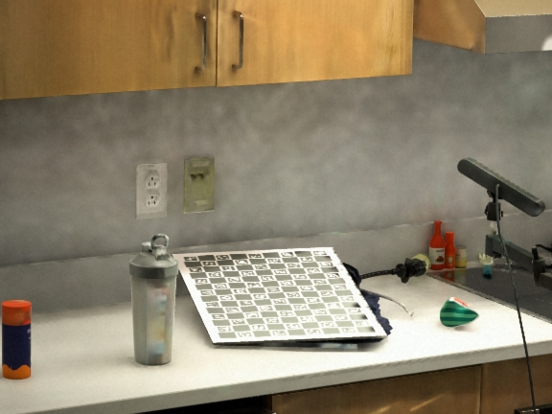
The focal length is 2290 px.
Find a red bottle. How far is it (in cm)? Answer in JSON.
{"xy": [449, 245], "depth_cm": 502.8}
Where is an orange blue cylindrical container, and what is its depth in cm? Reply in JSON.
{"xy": [21, 321], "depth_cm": 407.9}
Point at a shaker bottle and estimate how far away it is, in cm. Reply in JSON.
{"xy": [149, 290], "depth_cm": 417.2}
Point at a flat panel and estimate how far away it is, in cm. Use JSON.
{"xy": [307, 296], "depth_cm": 449.4}
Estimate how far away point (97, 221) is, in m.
4.62
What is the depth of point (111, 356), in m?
4.26
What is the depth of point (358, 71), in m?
4.46
